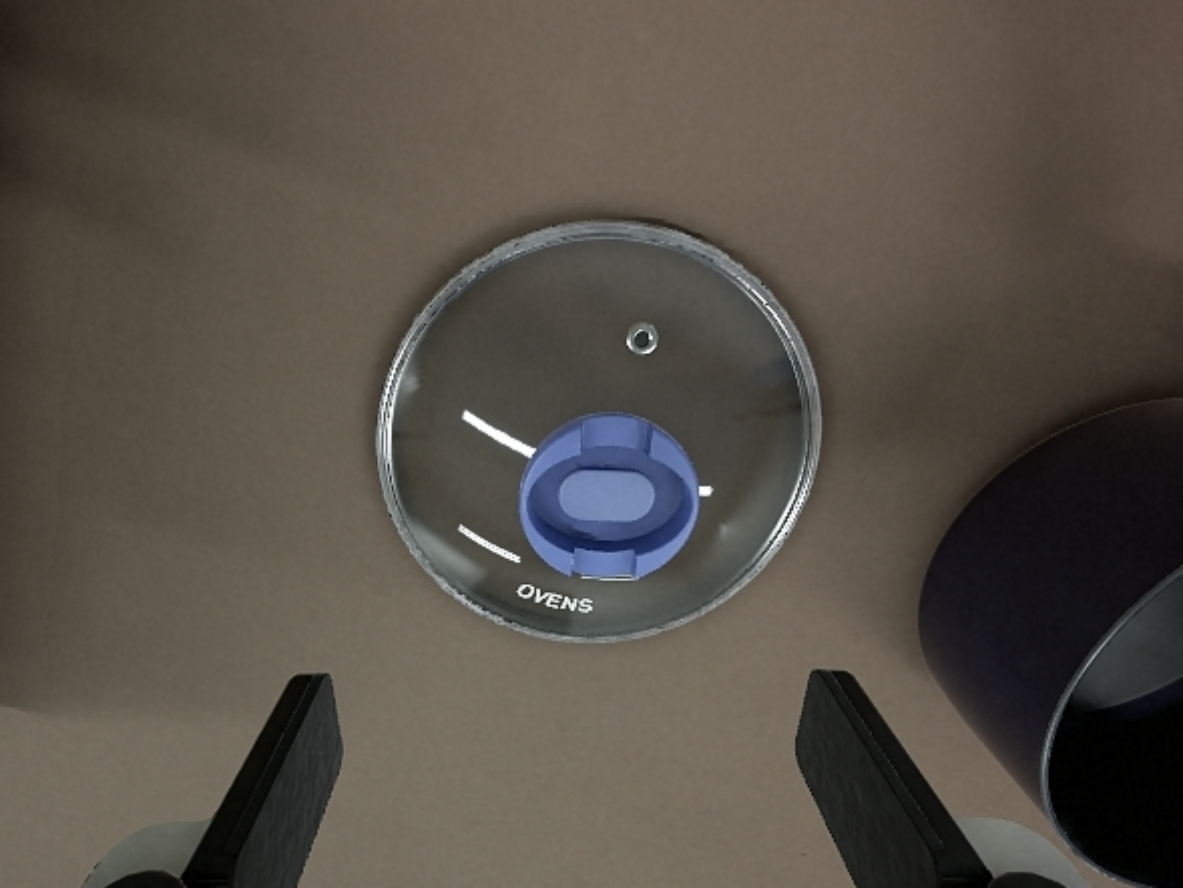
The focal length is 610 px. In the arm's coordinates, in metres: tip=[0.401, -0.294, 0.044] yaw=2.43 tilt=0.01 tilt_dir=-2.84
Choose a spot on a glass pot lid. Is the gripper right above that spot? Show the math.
Glass pot lid: at (599, 489)
Going straight down, the gripper lands at: (554, 484)
Gap right in the picture ≈ 0.015 m
Gap up in the picture ≈ 0.000 m
Picture right, in the arm's axes = (cos(yaw), sin(yaw)) = (cos(2.43), sin(2.43)) = (-0.757, 0.653)
Picture up, in the arm's axes = (-sin(yaw), cos(yaw)) = (-0.653, -0.757)
Move = gap right * picture right + gap up * picture up = 0.015 * (-0.757, 0.653) + 0.000 * (-0.653, -0.757) = (-0.011, 0.010) m
Goal = tip + move = (0.401, -0.294) + (-0.011, 0.010) = (0.390, -0.284) m
Distance to move = sqrt((-0.011)^2 + 0.010^2) = 0.015 m
Lined up (within 0.02 m)? 0.015 < 0.02, so yes
